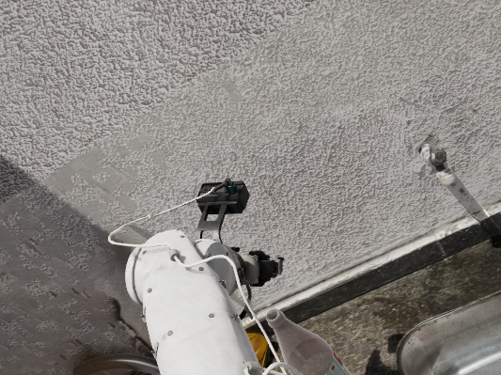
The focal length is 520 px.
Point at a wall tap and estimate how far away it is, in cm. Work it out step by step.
Location: (435, 160)
Opposite edges: (425, 143), (453, 181)
Apparent span = √((453 - 425)² + (181 - 143)²) = 47 px
Actual span ≈ 8.9 cm
Depth = focal length · actual span / apparent span = 520 · 8.9 / 47 = 98.5 cm
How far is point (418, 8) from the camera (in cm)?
81.8
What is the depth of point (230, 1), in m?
0.801
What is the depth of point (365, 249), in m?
1.110
